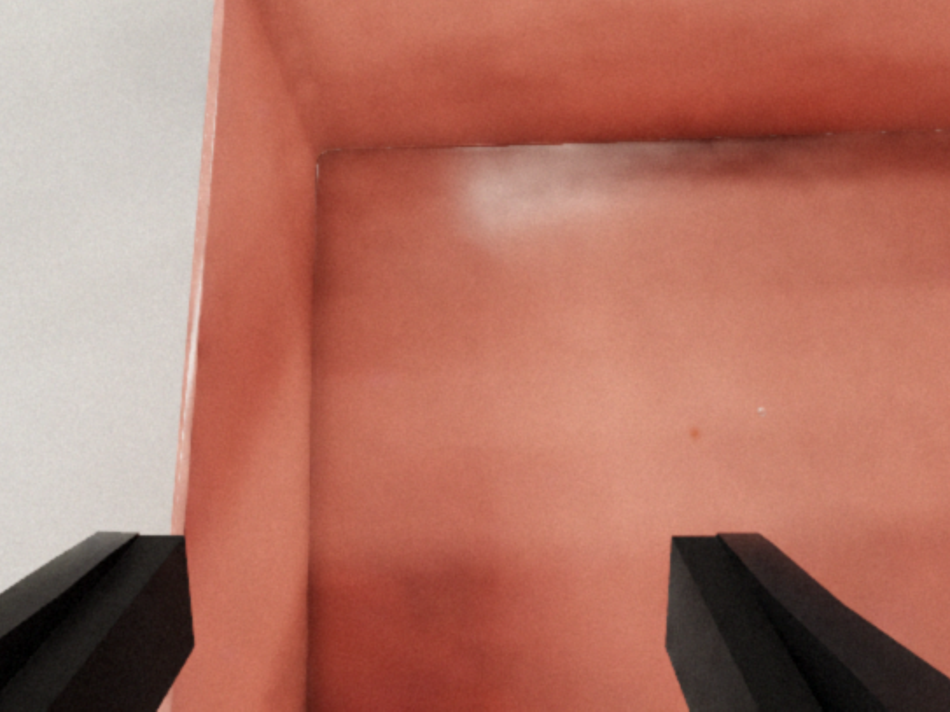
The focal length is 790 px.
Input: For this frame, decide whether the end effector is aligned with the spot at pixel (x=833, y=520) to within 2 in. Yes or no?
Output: No
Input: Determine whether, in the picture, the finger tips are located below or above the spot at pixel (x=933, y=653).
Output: Above
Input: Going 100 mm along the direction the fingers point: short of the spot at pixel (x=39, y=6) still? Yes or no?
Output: Yes
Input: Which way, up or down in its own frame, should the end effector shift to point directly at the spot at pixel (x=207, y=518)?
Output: Down
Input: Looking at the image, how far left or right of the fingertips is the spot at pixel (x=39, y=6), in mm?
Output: Left by 172 mm
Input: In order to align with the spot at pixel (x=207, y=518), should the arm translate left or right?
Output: Left
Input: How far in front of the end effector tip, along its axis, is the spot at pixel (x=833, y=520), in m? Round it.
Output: About 0.12 m
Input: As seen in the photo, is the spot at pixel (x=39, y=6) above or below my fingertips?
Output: Above
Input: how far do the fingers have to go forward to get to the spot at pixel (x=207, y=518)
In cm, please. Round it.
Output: About 4 cm
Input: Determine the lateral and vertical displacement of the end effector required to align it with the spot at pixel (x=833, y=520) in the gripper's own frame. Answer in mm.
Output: Right by 119 mm, down by 59 mm
